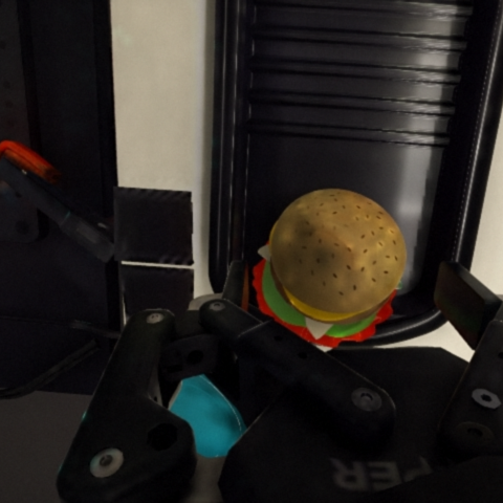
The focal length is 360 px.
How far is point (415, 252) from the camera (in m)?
0.233
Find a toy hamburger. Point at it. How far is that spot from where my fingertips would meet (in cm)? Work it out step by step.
Where the fingertips would meet: pixel (337, 267), depth ≈ 17.4 cm
Toy hamburger: pixel (334, 293), depth ≈ 15.5 cm
Forward = object depth − fingertip depth = 15.5 − 17.4 = -1.9 cm
Right of the fingertips ≈ -0.4 cm
Down from the fingertips ≈ 1.1 cm
Distance = √(forward² + right² + down²) = √((-1.9)² + (-0.4)² + 1.1²) = 2.2 cm
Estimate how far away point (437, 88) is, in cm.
21.0
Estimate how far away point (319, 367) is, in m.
0.082
